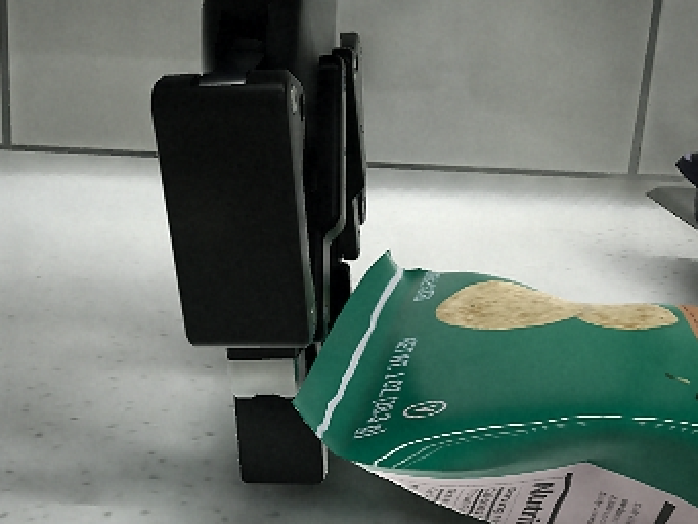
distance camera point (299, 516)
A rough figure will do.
Close to 25 centimetres.
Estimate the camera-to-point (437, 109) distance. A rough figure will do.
I'd say 67 centimetres.
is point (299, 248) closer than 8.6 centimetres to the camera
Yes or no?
no
